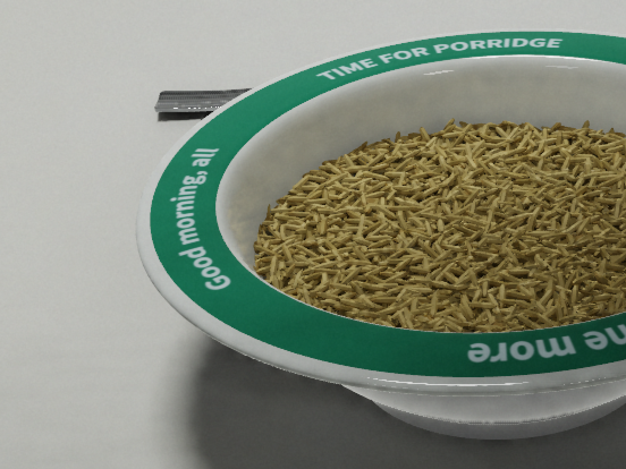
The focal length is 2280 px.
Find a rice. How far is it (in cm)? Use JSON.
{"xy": [455, 189], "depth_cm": 55.5}
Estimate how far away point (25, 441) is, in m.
0.535
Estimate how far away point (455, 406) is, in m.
0.493
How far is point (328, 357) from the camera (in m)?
0.469
